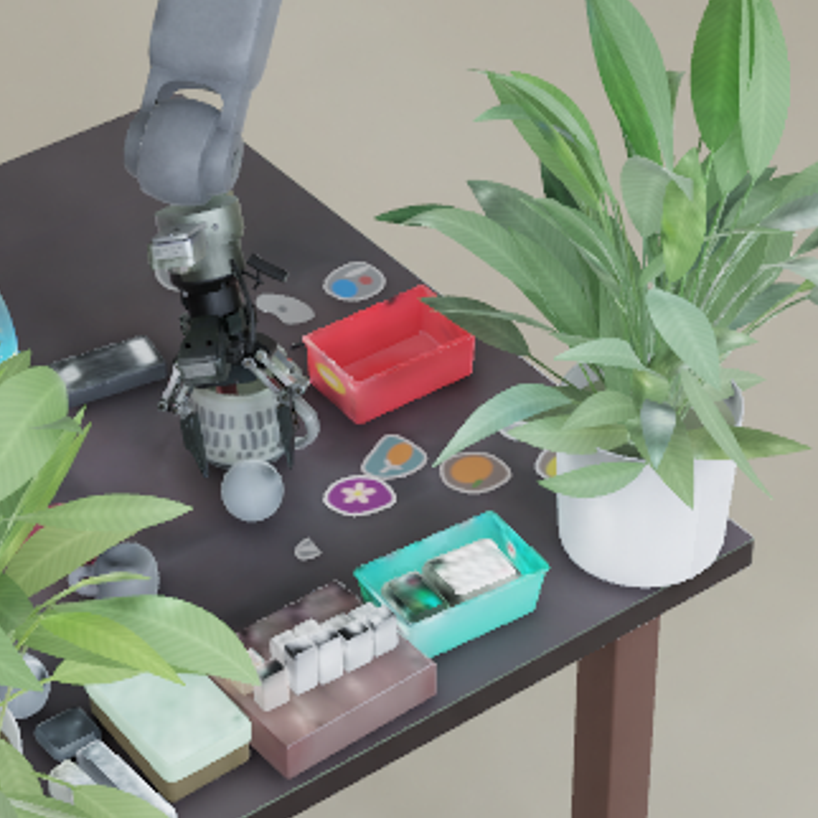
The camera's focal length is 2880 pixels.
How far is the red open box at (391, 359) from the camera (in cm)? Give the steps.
Physical size ≈ 10.5 cm
Endpoints: (368, 307), (411, 401)
Apparent size = √((411 - 368)² + (401 - 307)²) = 103 px
Distance from the camera = focal length · physical size / apparent size = 2880 · 10.5 / 103 = 293.6 cm
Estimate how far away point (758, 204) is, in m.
2.470
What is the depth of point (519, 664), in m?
2.467
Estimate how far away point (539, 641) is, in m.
2.490
